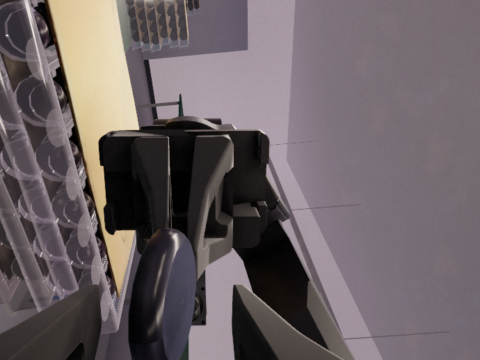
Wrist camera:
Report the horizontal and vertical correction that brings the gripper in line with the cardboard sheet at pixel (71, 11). Left: 0.101 metres / up: 0.110 metres
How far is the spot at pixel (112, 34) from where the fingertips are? 0.423 metres
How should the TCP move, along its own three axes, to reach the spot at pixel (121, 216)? Left: 0.039 metres / down: 0.031 metres / forward: 0.122 metres
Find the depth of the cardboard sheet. 0.303 metres
